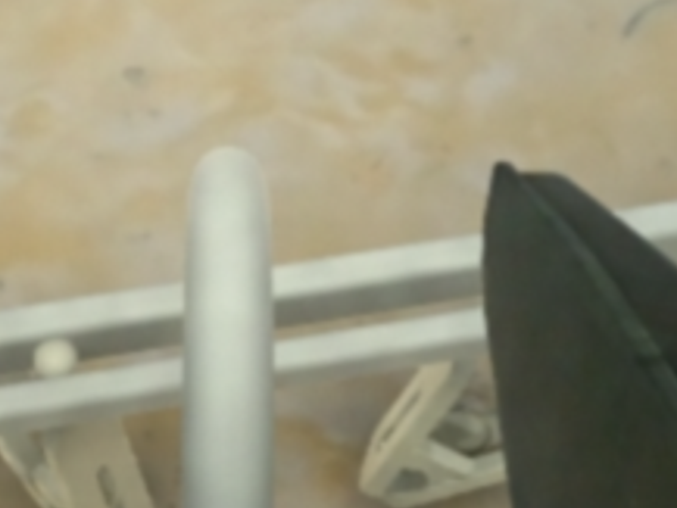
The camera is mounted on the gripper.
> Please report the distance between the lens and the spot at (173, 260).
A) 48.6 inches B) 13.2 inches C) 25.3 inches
B)
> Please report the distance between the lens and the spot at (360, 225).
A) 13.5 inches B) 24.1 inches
A)
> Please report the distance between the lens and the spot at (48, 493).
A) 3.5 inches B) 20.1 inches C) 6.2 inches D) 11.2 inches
D)
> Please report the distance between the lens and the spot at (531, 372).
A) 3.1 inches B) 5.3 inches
B)
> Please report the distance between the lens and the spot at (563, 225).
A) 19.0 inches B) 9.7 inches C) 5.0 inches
C)
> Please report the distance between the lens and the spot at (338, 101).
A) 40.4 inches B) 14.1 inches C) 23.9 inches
B)
